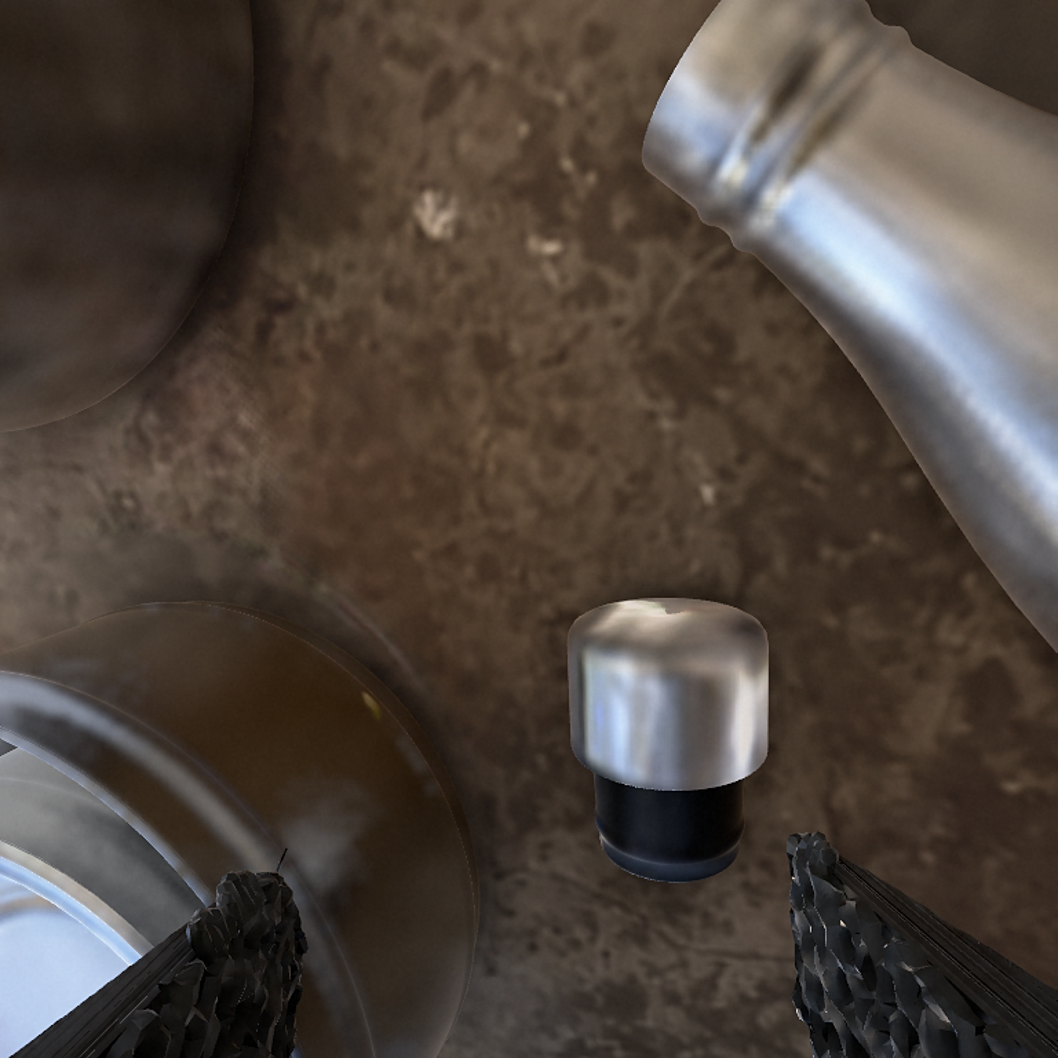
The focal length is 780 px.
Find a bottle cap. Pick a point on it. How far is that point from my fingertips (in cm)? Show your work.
Where the fingertips would meet: pixel (538, 902), depth ≈ 9.0 cm
Bottle cap: pixel (703, 677), depth ≈ 12.7 cm
Ahead = object depth − fingertip depth = 12.7 − 9.0 = 3.7 cm
Right of the fingertips ≈ 2.7 cm
Down from the fingertips ≈ -1.9 cm
Straight-line distance = √(ahead² + right² + down²) = √(3.7² + 2.7² + (-1.9)²) = 5.0 cm
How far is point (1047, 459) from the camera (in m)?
0.09
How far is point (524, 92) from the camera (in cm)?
15.1
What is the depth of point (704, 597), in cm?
16.0
